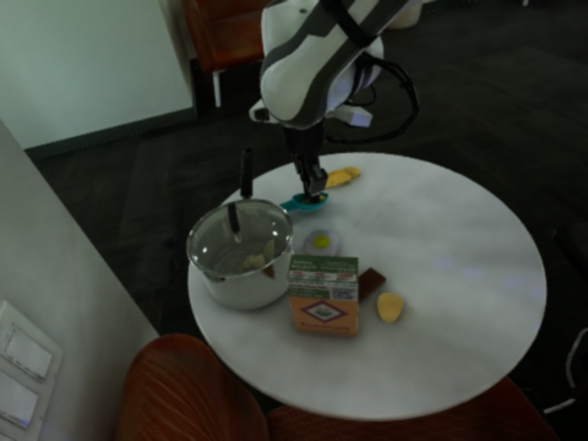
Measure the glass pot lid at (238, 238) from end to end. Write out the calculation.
True span ≈ 16.5 cm
Edge pixels: (192, 238), (290, 238)
Span in pixels = 290 − 192 = 98 px
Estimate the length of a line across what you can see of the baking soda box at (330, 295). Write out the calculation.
True span ≈ 8.8 cm
Edge pixels: (289, 295), (357, 296)
Span in pixels = √((357 − 289)² + (296 − 295)²) = 68 px
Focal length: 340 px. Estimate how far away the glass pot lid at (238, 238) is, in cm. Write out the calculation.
Depth = focal length × true span ÷ span in pixels = 340 × 16.5 ÷ 98 = 57.2 cm
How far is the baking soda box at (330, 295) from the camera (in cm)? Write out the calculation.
Depth = focal length × true span ÷ span in pixels = 340 × 8.8 ÷ 68 = 44.0 cm
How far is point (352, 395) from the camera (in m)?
0.434
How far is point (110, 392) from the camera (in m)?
0.509
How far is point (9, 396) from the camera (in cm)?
32.4
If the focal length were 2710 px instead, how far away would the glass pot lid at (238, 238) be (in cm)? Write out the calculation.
Depth = focal length × true span ÷ span in pixels = 2710 × 16.5 ÷ 98 = 456.3 cm
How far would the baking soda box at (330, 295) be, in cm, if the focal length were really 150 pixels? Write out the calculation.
Depth = focal length × true span ÷ span in pixels = 150 × 8.8 ÷ 68 = 19.4 cm
